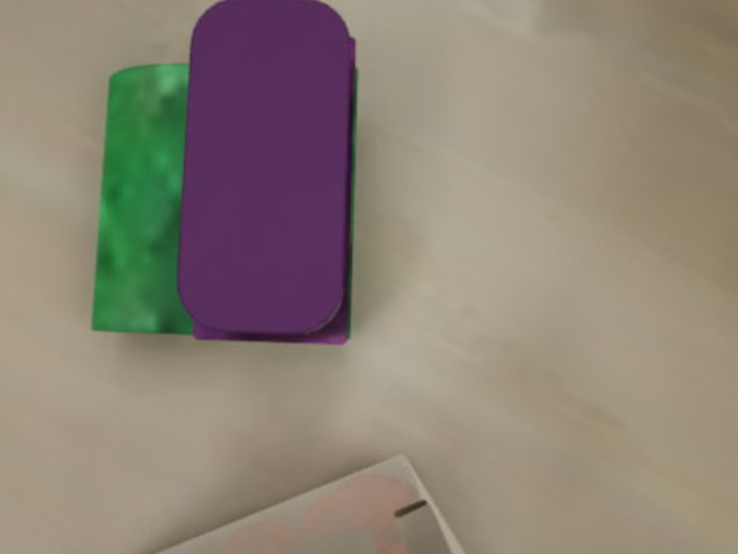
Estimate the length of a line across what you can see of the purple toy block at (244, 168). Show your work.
Actual span ≈ 2.9 cm
Opposite edges: (183, 167), (351, 172)
Span in the image = √((351 - 183)² + (172 - 167)²) = 168 px
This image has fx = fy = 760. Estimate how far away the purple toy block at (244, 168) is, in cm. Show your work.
Depth = focal length × actual span / span in the image = 760 × 2.9 / 168 = 13.1 cm
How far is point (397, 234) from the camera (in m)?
0.207
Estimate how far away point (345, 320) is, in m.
0.149
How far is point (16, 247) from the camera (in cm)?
21.0
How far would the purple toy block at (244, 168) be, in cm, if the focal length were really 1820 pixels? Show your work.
Depth = focal length × actual span / span in the image = 1820 × 2.9 / 168 = 31.4 cm
